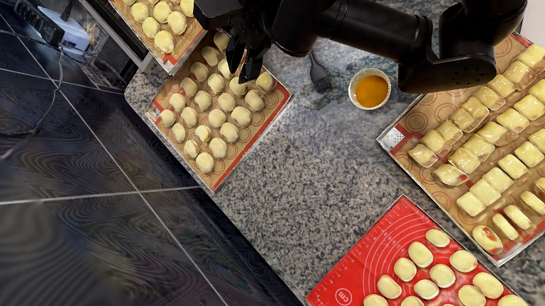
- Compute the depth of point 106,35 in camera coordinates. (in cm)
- Close to 130.7 cm.
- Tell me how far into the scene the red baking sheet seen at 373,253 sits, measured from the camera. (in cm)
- Somewhere near 87.3 cm.
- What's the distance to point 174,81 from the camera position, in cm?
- Approximately 113.5 cm.
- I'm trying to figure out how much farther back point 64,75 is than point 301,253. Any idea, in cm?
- Around 18.7 cm deeper.
